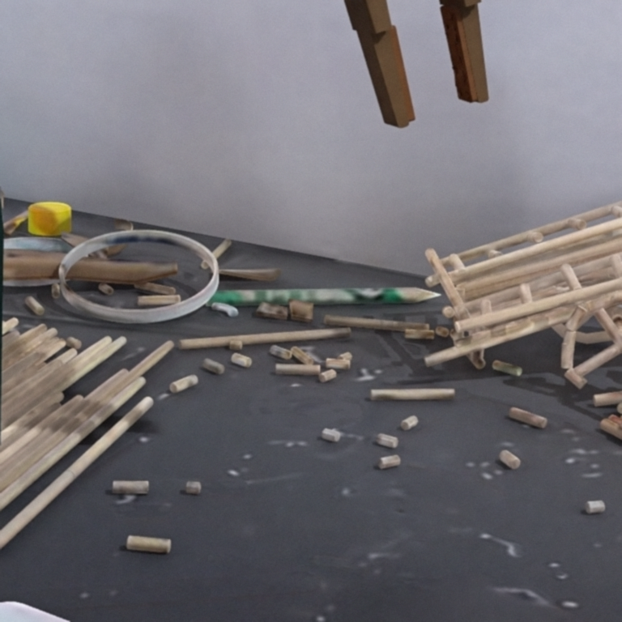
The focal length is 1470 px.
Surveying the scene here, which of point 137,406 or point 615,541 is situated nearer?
point 615,541

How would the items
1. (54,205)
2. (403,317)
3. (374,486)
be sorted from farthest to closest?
1. (54,205)
2. (403,317)
3. (374,486)

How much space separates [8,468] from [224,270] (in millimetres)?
314

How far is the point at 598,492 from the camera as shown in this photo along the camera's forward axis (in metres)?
0.583

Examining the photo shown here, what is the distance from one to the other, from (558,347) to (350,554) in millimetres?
277

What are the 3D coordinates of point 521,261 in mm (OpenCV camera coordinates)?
(109, -26, 763)

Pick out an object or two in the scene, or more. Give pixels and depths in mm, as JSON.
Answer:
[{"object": "stick offcut", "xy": [141, 543], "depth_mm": 515}, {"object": "wooden stick", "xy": [81, 359], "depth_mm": 689}, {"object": "white ring", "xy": [172, 239], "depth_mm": 850}, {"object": "yellow bottle cap", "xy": [50, 212], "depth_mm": 942}, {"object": "stick cart model", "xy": [550, 300], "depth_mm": 683}]

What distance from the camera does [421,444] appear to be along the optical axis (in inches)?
24.62

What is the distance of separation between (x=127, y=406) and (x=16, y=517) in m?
0.133

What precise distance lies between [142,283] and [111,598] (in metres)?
0.369

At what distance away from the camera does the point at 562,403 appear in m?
0.681

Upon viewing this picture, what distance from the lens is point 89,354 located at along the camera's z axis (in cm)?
69.7

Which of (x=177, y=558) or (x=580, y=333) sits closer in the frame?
(x=177, y=558)

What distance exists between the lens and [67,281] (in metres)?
0.846

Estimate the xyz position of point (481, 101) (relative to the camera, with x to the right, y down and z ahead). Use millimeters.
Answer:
(62, -76, 534)

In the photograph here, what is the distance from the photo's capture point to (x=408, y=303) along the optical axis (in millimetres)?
831

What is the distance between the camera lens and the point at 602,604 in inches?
19.39

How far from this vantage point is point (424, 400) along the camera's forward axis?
67.8cm
